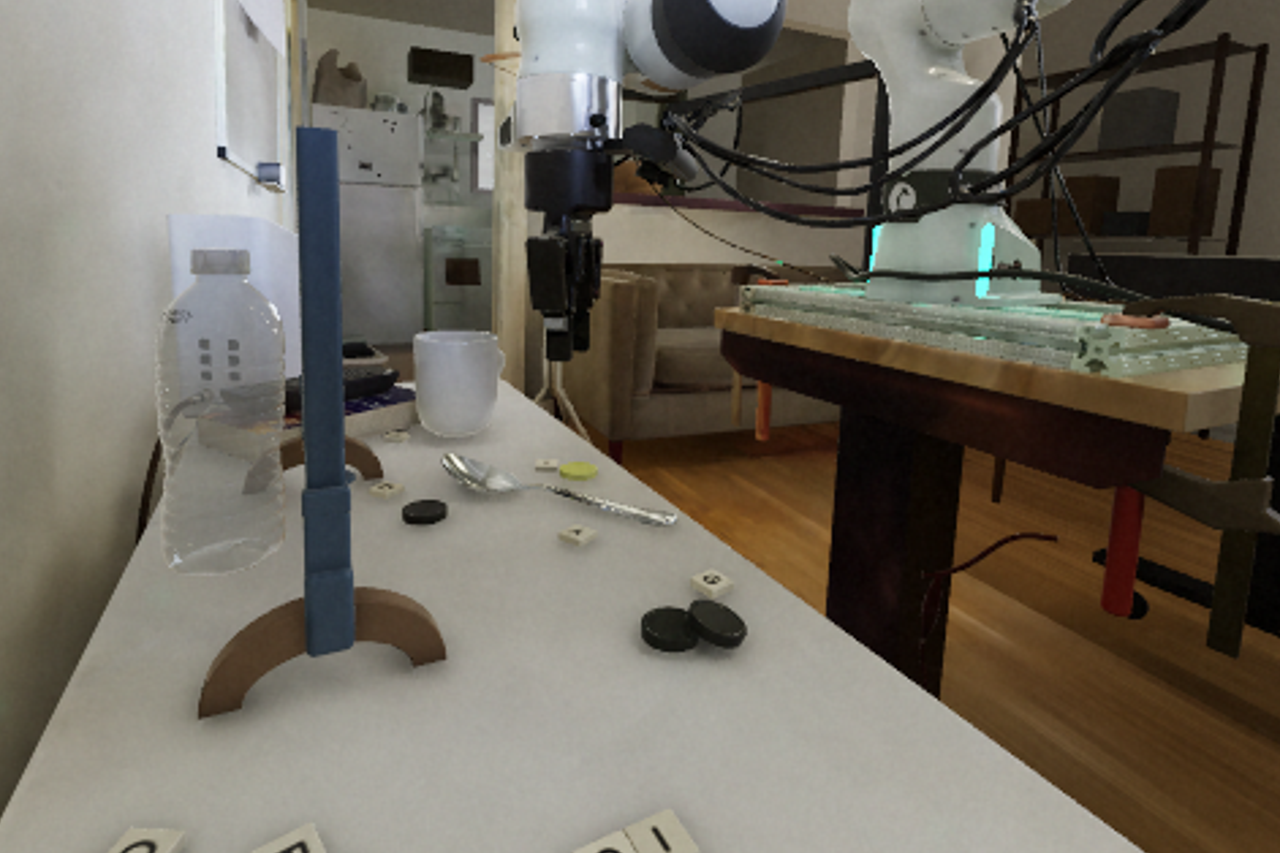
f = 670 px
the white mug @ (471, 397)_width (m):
0.078
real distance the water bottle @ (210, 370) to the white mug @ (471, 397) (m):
0.298
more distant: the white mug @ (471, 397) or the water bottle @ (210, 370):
white mug
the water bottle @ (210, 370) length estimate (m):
0.174
